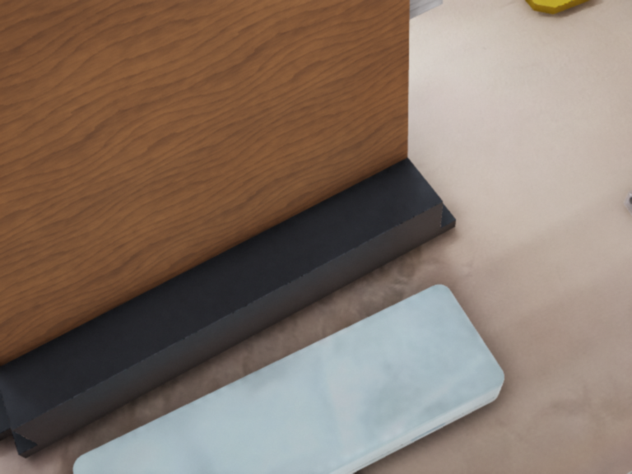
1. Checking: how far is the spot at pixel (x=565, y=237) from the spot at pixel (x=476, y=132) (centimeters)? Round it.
8 cm
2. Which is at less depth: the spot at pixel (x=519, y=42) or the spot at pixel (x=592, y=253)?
the spot at pixel (x=592, y=253)
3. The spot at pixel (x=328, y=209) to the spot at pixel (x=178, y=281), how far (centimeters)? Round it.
8 cm
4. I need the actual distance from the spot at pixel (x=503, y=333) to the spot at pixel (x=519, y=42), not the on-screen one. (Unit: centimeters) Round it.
20 cm
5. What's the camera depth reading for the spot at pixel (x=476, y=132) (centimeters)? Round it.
41 cm
